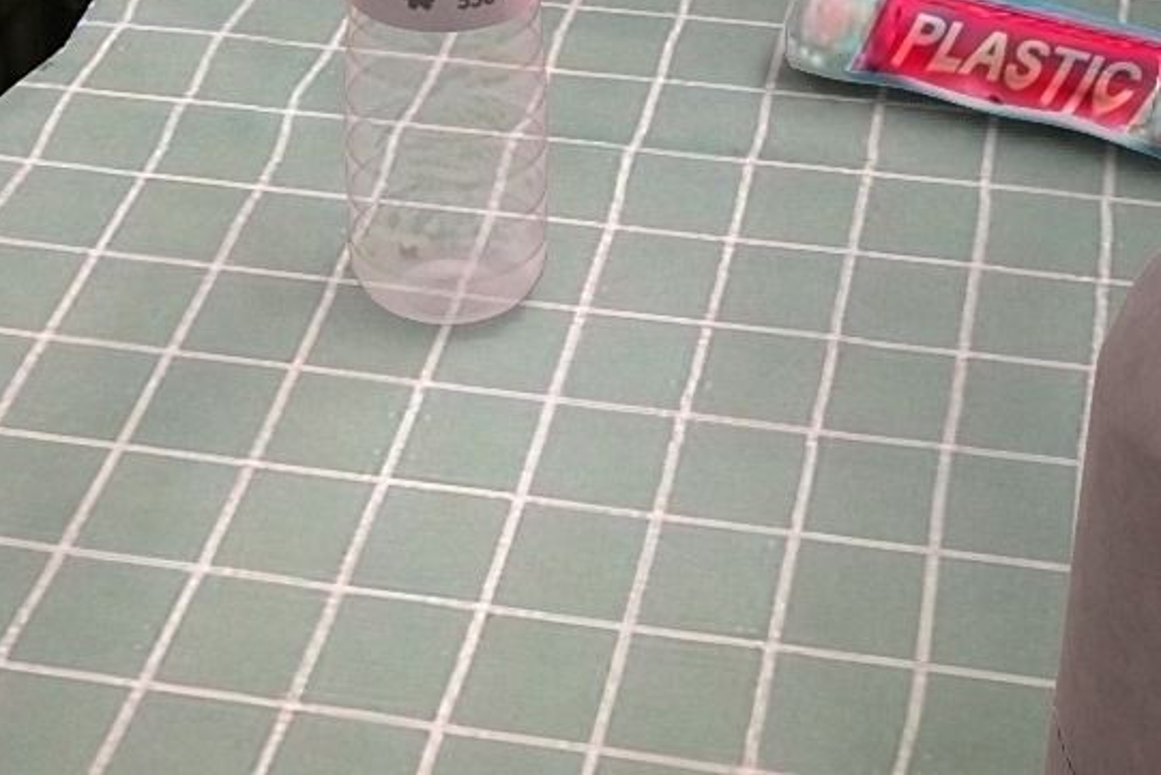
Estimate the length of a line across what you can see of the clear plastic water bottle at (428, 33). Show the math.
Physical span ≈ 5.6 cm
Edges: (345, 35), (542, 32)
Span in the image = √((542 - 345)² + (35 - 32)²) = 197 px
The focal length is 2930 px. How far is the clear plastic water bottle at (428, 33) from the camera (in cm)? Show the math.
Distance = focal length · physical span / span in the image = 2930 · 5.6 / 197 = 83.3 cm
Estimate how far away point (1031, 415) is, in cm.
83.2
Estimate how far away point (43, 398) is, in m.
0.844
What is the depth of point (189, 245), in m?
0.912
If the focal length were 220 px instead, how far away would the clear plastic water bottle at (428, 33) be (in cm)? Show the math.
Distance = focal length · physical span / span in the image = 220 · 5.6 / 197 = 6.3 cm
